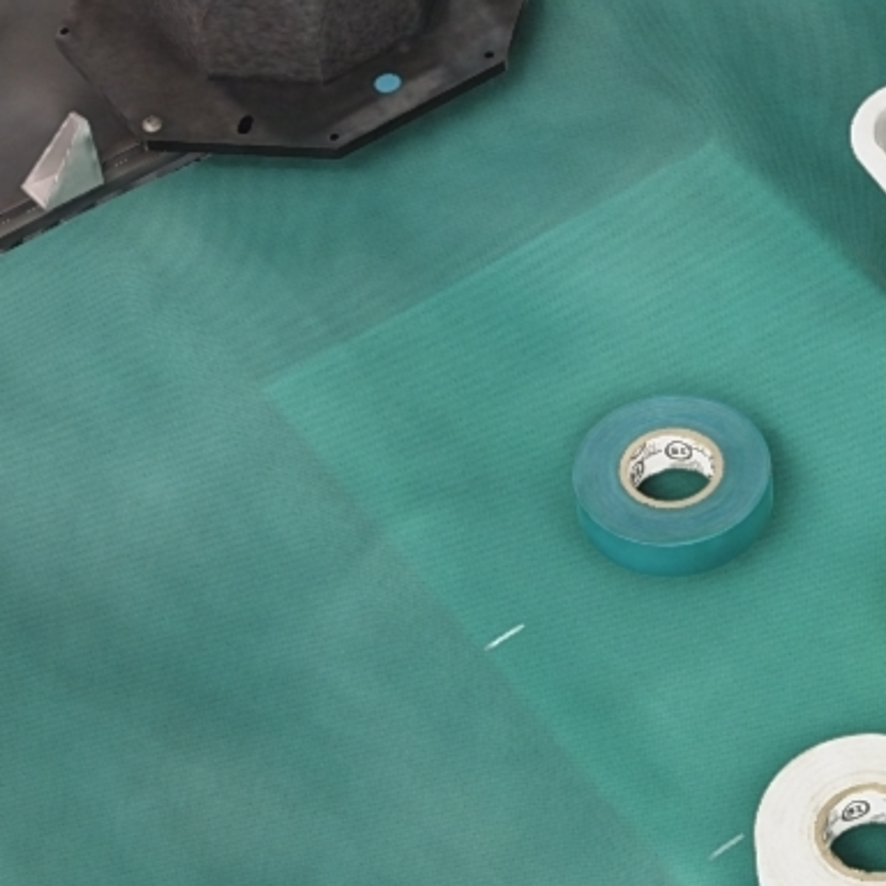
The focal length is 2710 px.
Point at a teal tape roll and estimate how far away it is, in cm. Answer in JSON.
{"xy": [637, 432], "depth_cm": 100.1}
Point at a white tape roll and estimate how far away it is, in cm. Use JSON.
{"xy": [831, 799], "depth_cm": 88.9}
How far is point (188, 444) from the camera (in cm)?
107.0
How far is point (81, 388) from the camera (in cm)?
109.5
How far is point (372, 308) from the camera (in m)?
1.083
